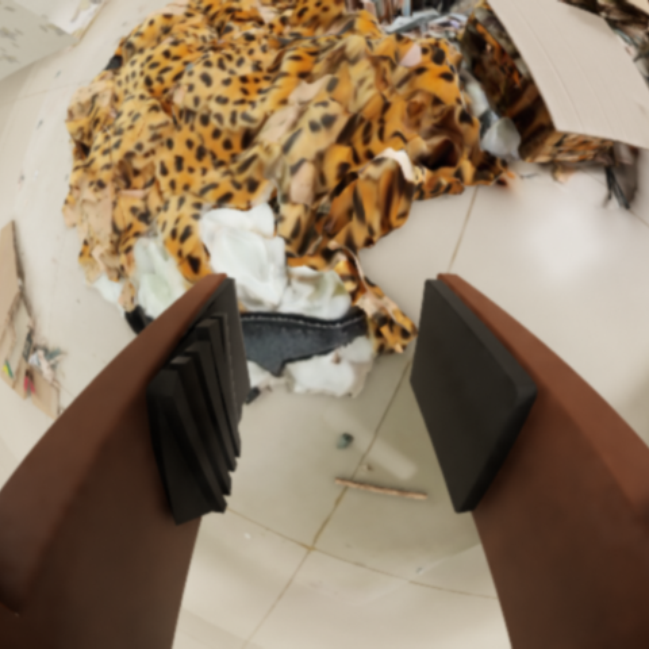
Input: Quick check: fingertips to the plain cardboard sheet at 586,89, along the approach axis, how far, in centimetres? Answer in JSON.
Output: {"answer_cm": 20.6}
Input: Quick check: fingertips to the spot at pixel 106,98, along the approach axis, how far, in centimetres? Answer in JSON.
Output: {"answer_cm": 30.6}
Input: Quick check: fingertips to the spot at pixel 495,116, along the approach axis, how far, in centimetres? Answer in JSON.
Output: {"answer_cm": 29.2}
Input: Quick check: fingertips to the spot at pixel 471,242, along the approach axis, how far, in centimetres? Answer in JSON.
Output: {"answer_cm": 25.3}
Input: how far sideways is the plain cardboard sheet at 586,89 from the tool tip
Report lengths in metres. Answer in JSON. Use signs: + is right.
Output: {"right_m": 0.266}
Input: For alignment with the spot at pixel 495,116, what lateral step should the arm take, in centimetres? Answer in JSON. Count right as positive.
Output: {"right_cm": 19.9}
